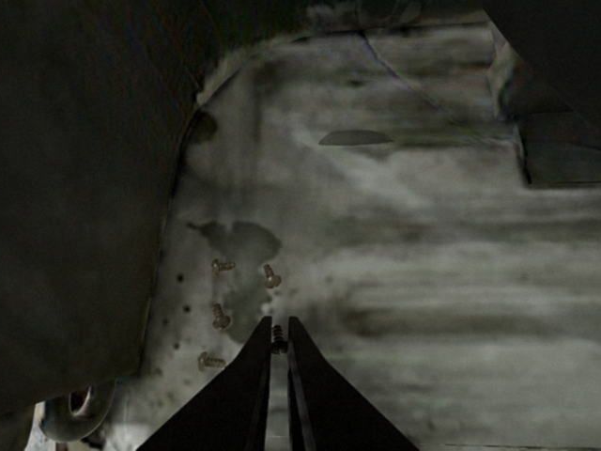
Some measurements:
- Work out how far the loose screw at <280, 346> is from the camera's viewpoint. Answer in centimetres. Return JSON.
- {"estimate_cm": 10.8}
- Work out how far the surface at <373, 113> is from the camera's viewpoint. Answer in centimetres. Return JSON.
- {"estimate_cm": 16.3}
- Work out how far the surface at <25, 207> is from the camera's viewpoint. Answer in centimetres. Return JSON.
- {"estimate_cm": 7.2}
- Work out how far the surface at <64, 284> is from the camera's viewpoint. Answer in centimetres. Return JSON.
- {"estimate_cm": 8.5}
